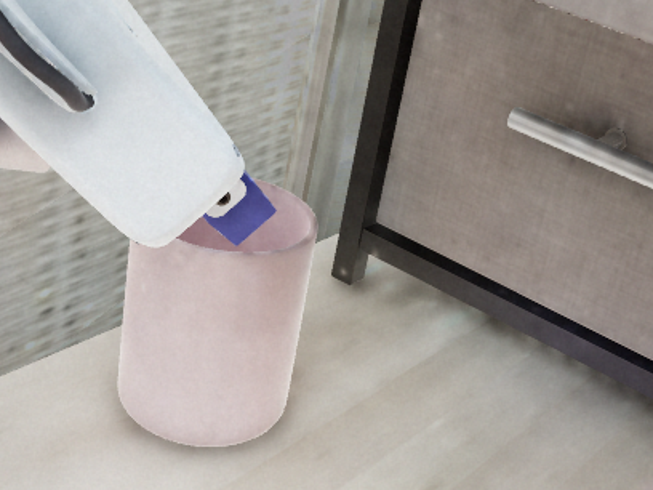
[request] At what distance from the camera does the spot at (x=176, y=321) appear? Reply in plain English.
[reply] The spot at (x=176, y=321) sits about 46.1 cm away.
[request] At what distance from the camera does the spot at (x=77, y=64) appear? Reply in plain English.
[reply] The spot at (x=77, y=64) sits about 26.4 cm away.
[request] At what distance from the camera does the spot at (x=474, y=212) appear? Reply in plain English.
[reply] The spot at (x=474, y=212) sits about 58.2 cm away.
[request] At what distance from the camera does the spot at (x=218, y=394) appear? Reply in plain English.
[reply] The spot at (x=218, y=394) sits about 47.5 cm away.
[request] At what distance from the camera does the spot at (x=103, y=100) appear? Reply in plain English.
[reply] The spot at (x=103, y=100) sits about 26.8 cm away.
